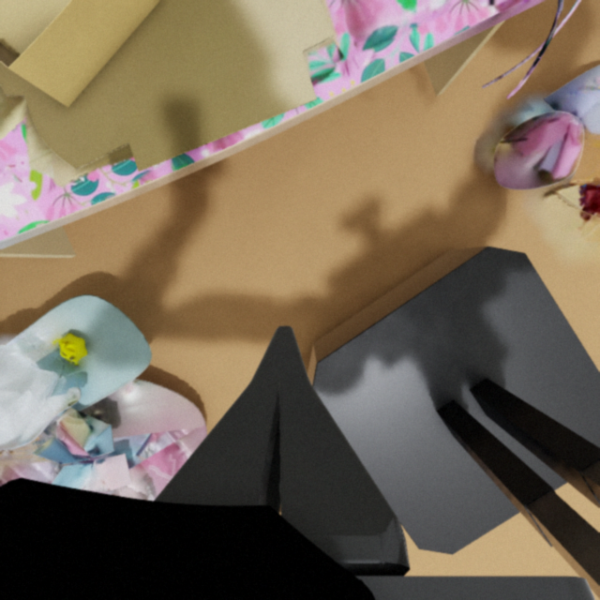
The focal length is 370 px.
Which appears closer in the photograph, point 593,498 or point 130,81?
point 130,81

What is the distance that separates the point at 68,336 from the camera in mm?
866

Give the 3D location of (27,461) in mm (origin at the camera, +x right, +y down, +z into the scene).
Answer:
(-764, 454, 1041)

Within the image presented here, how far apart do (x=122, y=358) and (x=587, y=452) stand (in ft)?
3.095

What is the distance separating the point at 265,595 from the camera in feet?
0.054

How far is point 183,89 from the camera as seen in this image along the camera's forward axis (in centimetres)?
34.1

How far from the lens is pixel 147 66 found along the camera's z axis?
339 millimetres

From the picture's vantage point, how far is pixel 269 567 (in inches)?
0.64

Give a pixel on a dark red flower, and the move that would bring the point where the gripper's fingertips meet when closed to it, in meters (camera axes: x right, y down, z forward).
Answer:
[586,193], offset (0.793, -0.306, 0.890)

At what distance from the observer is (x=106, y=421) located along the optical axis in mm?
1039

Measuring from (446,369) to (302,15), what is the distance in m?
0.778

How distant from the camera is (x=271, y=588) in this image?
16 mm

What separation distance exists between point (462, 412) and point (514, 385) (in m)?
0.171

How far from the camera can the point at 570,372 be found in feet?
2.915

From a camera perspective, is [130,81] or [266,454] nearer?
[266,454]

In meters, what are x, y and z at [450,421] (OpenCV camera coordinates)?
(0.336, 0.271, 0.828)

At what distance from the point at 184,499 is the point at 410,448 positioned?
0.950 metres

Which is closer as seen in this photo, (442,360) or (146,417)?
(442,360)
